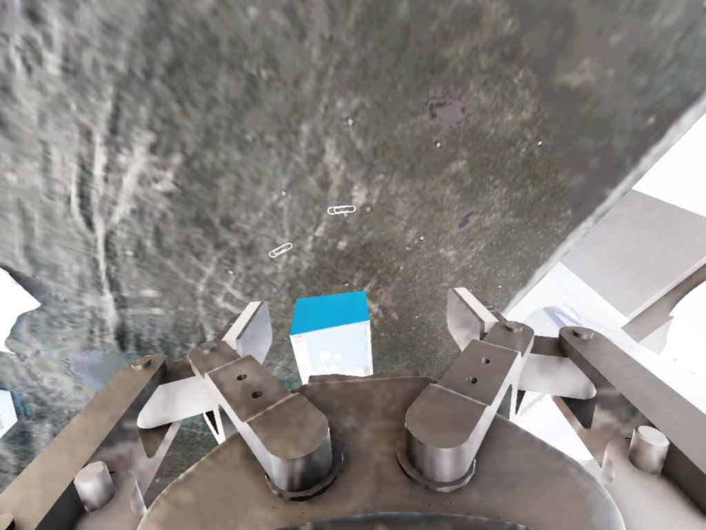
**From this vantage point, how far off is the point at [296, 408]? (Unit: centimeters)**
6.3 centimetres

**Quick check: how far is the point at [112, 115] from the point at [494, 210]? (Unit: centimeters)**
35.3 centimetres

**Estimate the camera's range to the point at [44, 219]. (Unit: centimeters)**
29.8 centimetres

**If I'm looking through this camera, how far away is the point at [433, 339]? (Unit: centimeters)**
40.0 centimetres

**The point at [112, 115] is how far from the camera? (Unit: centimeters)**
25.3 centimetres

